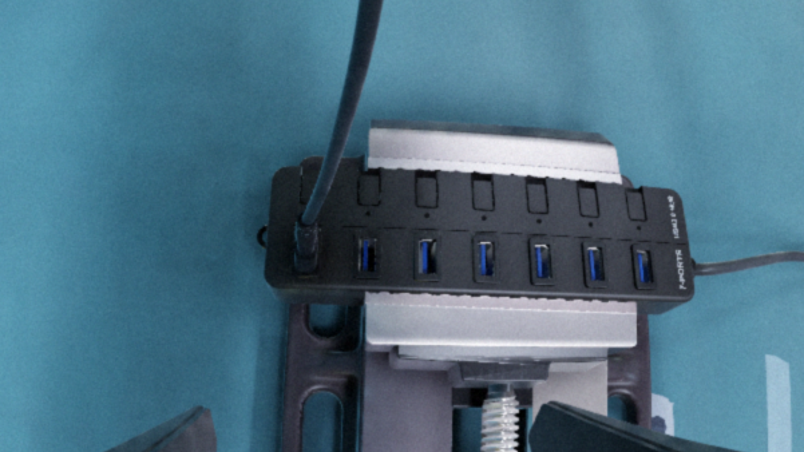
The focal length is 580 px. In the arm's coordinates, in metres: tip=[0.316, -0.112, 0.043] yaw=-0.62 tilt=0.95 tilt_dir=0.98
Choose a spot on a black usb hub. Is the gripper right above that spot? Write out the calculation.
Black usb hub: pixel (565, 218)
Where the gripper would land: (362, 424)
Error right in the image ≈ 0.075 m
Error up in the image ≈ 0.071 m
Image right, in the arm's axes = (cos(yaw), sin(yaw)) = (cos(-0.62), sin(-0.62)) = (0.814, -0.581)
Image up, in the arm's axes = (-sin(yaw), cos(yaw)) = (0.581, 0.814)
Move = error right × image right + error up × image up = 0.075 × (0.814, -0.581) + 0.071 × (0.581, 0.814) = (0.102, 0.014) m
New position = tip + move = (0.316, -0.112) + (0.102, 0.014) = (0.418, -0.098) m
Distance to move = √(0.102² + 0.014²) = 0.103 m
Lined up (within 0.02 m)? 0.103 ≥ 0.02, so no
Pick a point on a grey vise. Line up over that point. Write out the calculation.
Grey vise: pixel (585, 361)
Where the gripper would land: (362, 424)
Error right in the image ≈ 0.080 m
Error up in the image ≈ 0.019 m
Image right, in the arm's axes = (cos(yaw), sin(yaw)) = (cos(-0.62), sin(-0.62)) = (0.814, -0.581)
Image up, in the arm's axes = (-sin(yaw), cos(yaw)) = (0.581, 0.814)
Move = error right × image right + error up × image up = 0.080 × (0.814, -0.581) + 0.019 × (0.581, 0.814) = (0.076, -0.031) m
New position = tip + move = (0.316, -0.112) + (0.076, -0.031) = (0.392, -0.143) m
Distance to move = √(0.076² + (-0.031)²) = 0.082 m
Lined up before the move (within 0.02 m)? 0.082 ≥ 0.02, so no
